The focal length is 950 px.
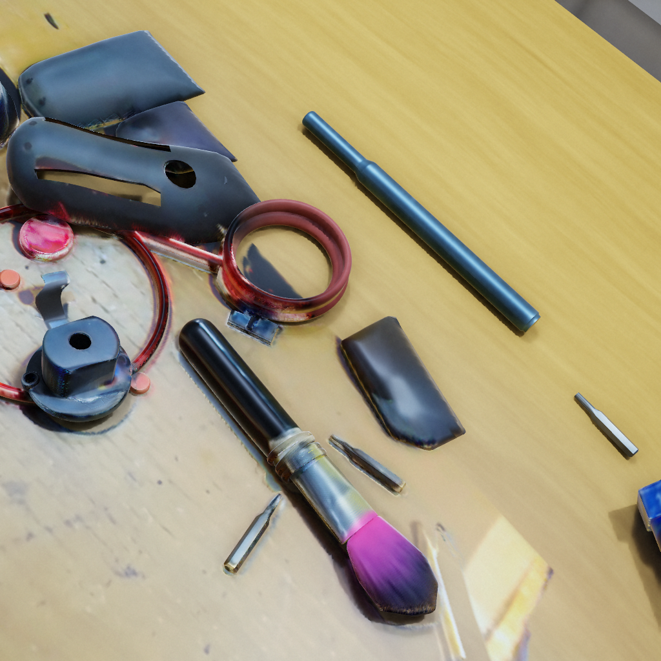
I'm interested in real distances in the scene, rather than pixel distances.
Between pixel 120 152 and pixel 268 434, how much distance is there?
0.106m

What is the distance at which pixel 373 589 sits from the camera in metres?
0.271

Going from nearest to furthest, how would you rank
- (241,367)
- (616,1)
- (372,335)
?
(241,367) → (372,335) → (616,1)

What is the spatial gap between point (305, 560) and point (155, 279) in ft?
0.341

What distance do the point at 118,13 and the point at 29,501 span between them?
0.201 m

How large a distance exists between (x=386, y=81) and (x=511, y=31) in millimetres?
75

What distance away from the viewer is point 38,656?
0.250m

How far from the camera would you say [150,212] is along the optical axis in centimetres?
31.4

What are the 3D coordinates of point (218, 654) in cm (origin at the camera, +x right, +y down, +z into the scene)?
(-3.1, 8.9, 26.2)

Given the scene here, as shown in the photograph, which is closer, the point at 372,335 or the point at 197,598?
the point at 197,598

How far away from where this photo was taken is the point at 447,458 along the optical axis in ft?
1.017

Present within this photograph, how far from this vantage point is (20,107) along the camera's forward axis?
0.338 metres

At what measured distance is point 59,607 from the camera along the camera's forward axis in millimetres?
258

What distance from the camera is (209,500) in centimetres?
28.3

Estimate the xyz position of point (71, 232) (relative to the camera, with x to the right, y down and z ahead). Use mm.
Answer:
(-85, -32, 314)

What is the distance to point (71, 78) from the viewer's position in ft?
1.098

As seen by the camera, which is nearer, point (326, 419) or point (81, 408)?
point (81, 408)
